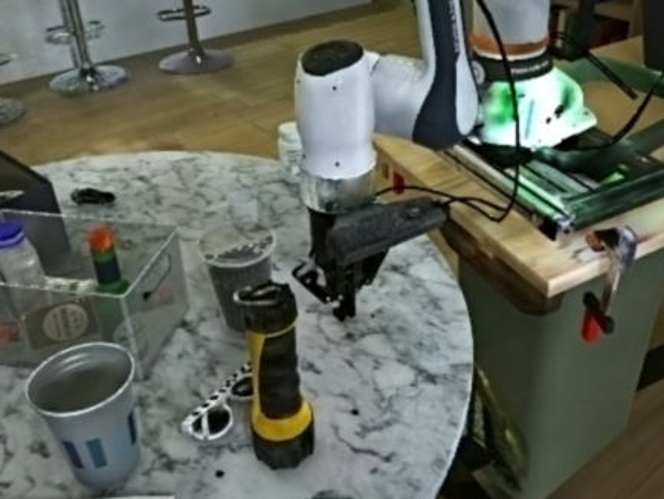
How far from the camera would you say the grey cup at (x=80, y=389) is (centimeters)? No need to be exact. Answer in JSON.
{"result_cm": 75}
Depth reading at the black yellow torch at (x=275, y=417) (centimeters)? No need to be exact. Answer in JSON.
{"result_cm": 71}
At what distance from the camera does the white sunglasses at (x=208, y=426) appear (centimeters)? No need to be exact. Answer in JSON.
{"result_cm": 79}
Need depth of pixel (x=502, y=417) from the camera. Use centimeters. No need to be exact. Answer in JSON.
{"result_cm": 144}
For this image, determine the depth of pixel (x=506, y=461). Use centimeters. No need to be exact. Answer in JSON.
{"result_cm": 149}
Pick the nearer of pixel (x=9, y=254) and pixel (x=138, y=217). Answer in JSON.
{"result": "pixel (x=9, y=254)"}
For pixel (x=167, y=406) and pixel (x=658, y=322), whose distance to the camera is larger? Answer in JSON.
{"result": "pixel (x=658, y=322)"}
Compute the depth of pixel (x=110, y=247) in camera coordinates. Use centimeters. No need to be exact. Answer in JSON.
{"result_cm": 79}
